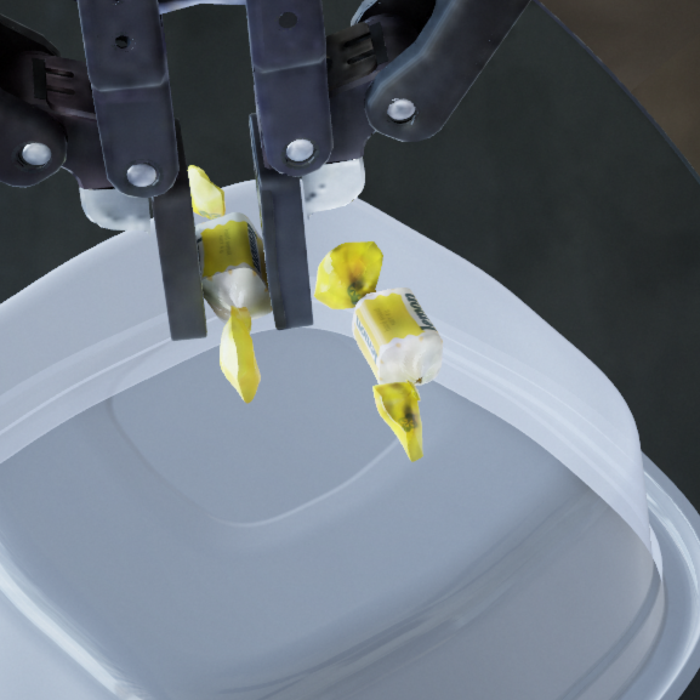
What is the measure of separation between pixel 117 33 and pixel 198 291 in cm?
6.3

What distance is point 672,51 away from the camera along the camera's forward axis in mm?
1906

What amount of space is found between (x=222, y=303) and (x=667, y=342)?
6.86 inches

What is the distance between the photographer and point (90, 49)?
0.345m

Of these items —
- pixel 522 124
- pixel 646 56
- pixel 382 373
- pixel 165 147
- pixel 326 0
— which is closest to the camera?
pixel 165 147

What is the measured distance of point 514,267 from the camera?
1.841 ft

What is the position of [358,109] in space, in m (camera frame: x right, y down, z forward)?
(0.001, -0.041, 0.371)

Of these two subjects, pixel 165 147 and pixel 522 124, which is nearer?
pixel 165 147

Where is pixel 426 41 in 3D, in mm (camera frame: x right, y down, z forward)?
(13, -51, 357)

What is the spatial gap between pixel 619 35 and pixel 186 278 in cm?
158.4

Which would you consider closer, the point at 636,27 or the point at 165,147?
the point at 165,147

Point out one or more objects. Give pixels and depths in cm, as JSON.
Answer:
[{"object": "sweet", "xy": [396, 343], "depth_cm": 43.3}]

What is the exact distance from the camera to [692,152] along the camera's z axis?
1.799 meters

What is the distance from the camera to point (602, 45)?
191.6 centimetres

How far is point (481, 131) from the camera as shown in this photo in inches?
23.83

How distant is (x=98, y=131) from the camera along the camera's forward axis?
36.8 centimetres

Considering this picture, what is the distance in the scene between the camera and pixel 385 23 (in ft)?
1.229

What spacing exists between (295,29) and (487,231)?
232mm
